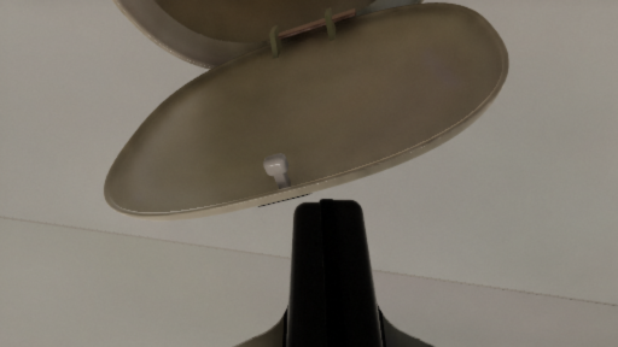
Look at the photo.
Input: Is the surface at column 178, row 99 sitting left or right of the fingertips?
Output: Horizontally, the surface at column 178, row 99 is offset from the gripper to the left.
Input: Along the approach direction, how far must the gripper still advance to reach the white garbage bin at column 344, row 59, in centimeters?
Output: Moving straight along its axis, the tool tip reaches the level of the white garbage bin at column 344, row 59 after 9.3 cm.
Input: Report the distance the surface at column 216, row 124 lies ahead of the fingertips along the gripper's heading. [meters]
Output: Projected onto the approach axis, the distance from the fingertips to the surface at column 216, row 124 comes to 0.072 m.
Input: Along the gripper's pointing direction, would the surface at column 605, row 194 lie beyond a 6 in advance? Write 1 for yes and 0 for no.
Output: 1
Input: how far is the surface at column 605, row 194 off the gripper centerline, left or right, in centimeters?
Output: Lining my fingers up with the surface at column 605, row 194 takes a sideways move of 25.2 cm to the right.
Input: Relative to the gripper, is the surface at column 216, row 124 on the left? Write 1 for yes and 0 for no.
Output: 1
